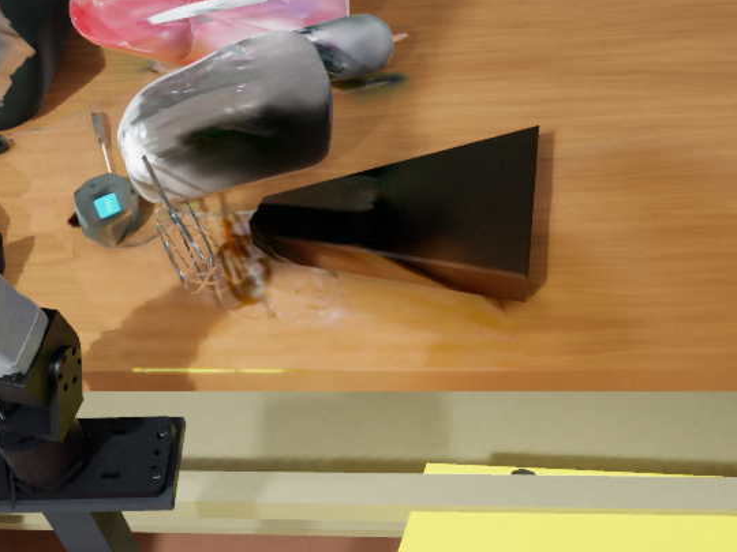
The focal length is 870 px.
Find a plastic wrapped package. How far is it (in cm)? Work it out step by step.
Position in the image: (247, 106)
Endpoints: (148, 200), (334, 108)
Apparent span = sqrt((334 - 148)^2 + (200 - 108)^2) = 208 px
Physical span ≈ 21.4 cm
Distance from the camera = focal length * physical span / apparent span = 870 * 21.4 / 208 = 89.5 cm
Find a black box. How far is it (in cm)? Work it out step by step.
Position in the image: (455, 236)
Endpoints: (269, 195), (532, 214)
Apparent span = sqrt((532 - 269)^2 + (214 - 195)^2) = 264 px
Physical span ≈ 25.8 cm
Distance from the camera = focal length * physical span / apparent span = 870 * 25.8 / 264 = 85.0 cm
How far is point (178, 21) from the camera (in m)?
1.013
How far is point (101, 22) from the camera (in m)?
1.000
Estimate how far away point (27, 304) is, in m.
0.613
